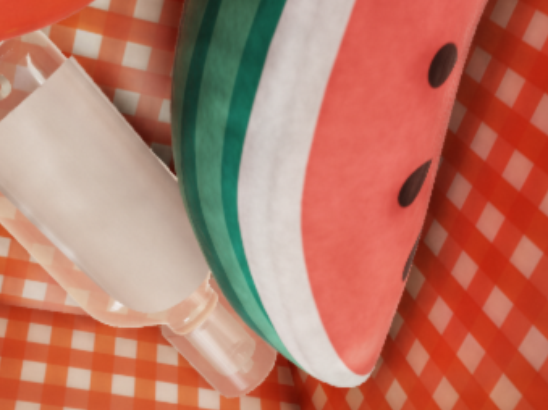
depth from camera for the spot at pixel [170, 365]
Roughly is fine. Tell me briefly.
0.19 m or so.
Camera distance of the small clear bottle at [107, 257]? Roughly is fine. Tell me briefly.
I'd say 0.16 m.
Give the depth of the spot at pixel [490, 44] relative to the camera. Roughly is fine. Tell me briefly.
About 0.15 m.
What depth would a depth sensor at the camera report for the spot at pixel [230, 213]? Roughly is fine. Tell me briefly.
I'd say 0.13 m.
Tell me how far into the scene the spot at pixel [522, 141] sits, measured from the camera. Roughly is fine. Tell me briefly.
Maybe 0.14 m.
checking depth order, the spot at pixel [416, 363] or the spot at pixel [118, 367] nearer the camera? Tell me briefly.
It looks like the spot at pixel [416, 363] is nearer.
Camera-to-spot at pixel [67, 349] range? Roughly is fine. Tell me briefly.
The spot at pixel [67, 349] sits about 0.18 m away.
